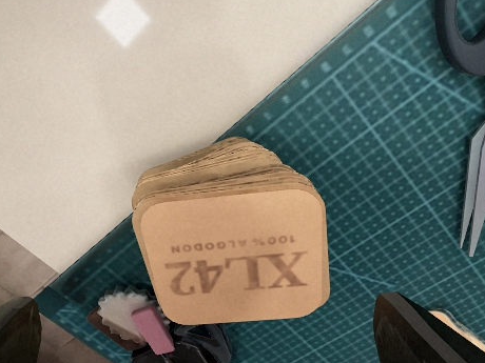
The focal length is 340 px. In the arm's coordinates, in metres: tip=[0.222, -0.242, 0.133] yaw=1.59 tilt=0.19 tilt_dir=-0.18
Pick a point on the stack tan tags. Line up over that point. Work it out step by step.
Stack tan tags: pixel (183, 240)
Spot straight below the gripper: (216, 249)
Offset right in the image ≈ -0.011 m
Offset up in the image ≈ 0.003 m
Image right, in the arm's axes = (cos(yaw), sin(yaw)) = (cos(1.59), sin(1.59)) = (-0.019, 1.000)
Image up, in the arm's axes = (-sin(yaw), cos(yaw)) = (-1.000, -0.019)
Move = offset right × image right + offset up × image up = -0.011 × (-0.019, 1.000) + 0.003 × (-1.000, -0.019) = (-0.003, -0.011) m
Target = tip + move = (0.222, -0.242) + (-0.003, -0.011) = (0.219, -0.253) m
Distance to move = √((-0.003)² + (-0.011)²) = 0.011 m
Lined up before moving (within 0.02 m)? 0.011 < 0.02, so yes
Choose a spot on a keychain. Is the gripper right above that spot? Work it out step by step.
Keychain: pixel (132, 317)
Spot straight below the gripper: (216, 249)
Offset right in the image ≈ -0.047 m
Offset up in the image ≈ -0.074 m
Image right, in the arm's axes = (cos(yaw), sin(yaw)) = (cos(1.59), sin(1.59)) = (-0.019, 1.000)
Image up, in the arm's axes = (-sin(yaw), cos(yaw)) = (-1.000, -0.019)
Move = offset right × image right + offset up × image up = -0.047 × (-0.019, 1.000) + (-0.074) × (-1.000, -0.019) = (0.075, -0.046) m
Target = tip + move = (0.222, -0.242) + (0.075, -0.046) = (0.297, -0.288) m
Distance to move = √(0.075² + (-0.046)²) = 0.088 m
Lined up (within 0.02 m)? 0.088 ≥ 0.02, so no
